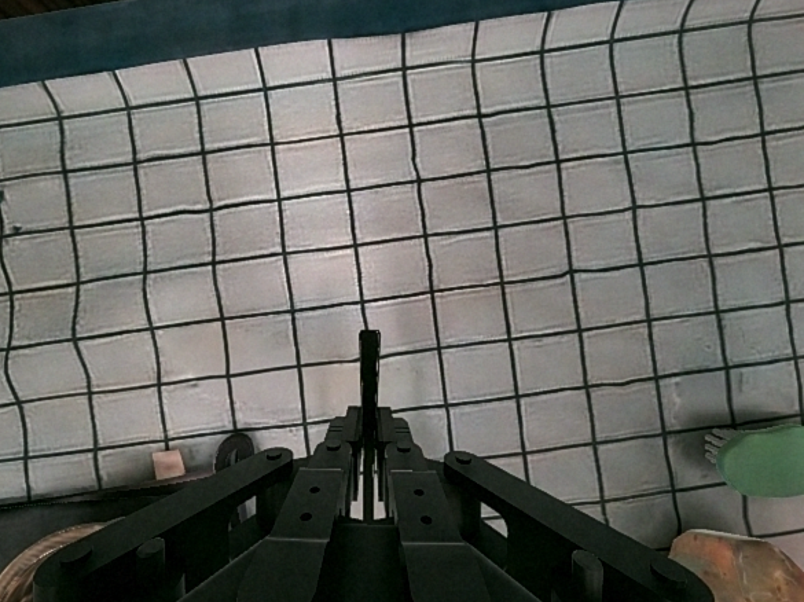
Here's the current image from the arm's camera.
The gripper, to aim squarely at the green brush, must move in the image down.
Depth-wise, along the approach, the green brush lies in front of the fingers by 0.054 m.
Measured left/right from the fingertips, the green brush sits 0.244 m right.
